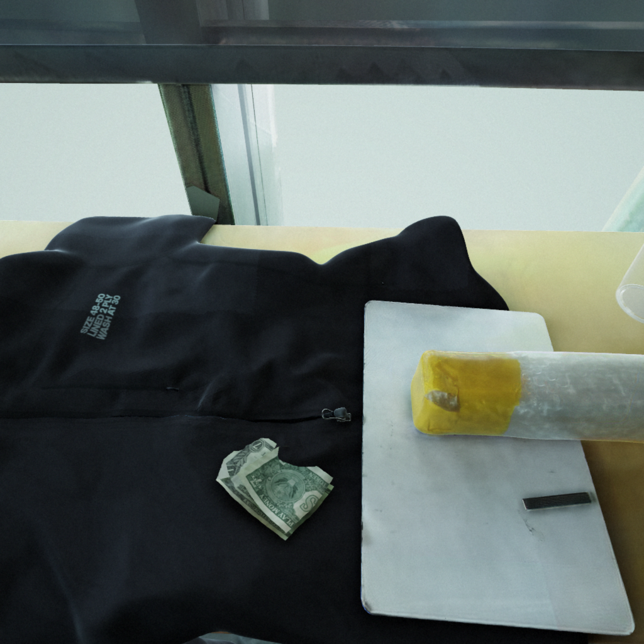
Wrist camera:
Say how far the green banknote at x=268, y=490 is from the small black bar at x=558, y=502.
24.0 cm
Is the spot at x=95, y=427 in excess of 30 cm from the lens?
Yes
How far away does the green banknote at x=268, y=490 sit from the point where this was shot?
37.6 cm
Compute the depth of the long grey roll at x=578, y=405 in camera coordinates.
37.3 cm
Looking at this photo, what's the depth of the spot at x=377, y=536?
36.0 cm
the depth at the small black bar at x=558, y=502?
37.7 cm
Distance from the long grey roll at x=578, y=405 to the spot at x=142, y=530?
36.4 cm
